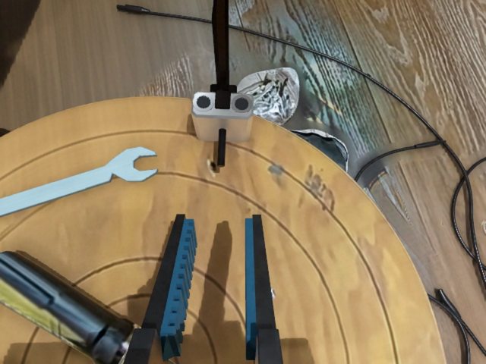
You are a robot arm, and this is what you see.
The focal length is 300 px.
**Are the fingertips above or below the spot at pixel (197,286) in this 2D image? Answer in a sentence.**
The fingertips appear above the spot at pixel (197,286) in the 2D image.

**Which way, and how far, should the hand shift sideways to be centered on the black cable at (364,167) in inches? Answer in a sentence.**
For the fingers to line up with the black cable at (364,167), the hand should shift 6.2 in right.

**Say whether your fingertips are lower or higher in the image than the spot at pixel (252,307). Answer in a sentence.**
The fingertips are higher in the image.

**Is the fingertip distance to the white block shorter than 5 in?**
Yes

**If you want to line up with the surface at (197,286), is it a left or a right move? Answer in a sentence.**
The side of the gripper that the surface at (197,286) is on is the left.

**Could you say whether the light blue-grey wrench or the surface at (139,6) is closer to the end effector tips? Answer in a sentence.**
The hand is nearer to either the light blue-grey wrench or the surface at (139,6), and that one is the light blue-grey wrench.

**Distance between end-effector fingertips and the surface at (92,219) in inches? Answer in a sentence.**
Right now, the surface at (92,219) is 4.1 in from the gripper tips.

